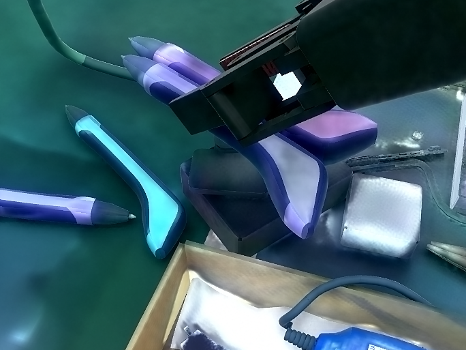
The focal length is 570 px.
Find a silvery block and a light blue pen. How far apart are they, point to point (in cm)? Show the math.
Silvery block: pixel (396, 224), depth: about 40.7 cm
Light blue pen: pixel (158, 216), depth: about 41.8 cm
Difference across the image: about 17.2 cm
Depth difference = 41.8 - 40.7 = 1.1 cm
Straight-line distance = sqrt(difference across the image^2 + depth difference^2) = sqrt(17.2^2 + 1.1^2) = 17.2 cm
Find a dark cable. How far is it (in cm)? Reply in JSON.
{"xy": [405, 290], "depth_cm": 35.0}
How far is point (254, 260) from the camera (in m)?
0.357
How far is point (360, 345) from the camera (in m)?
0.327
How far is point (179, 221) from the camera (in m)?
0.420
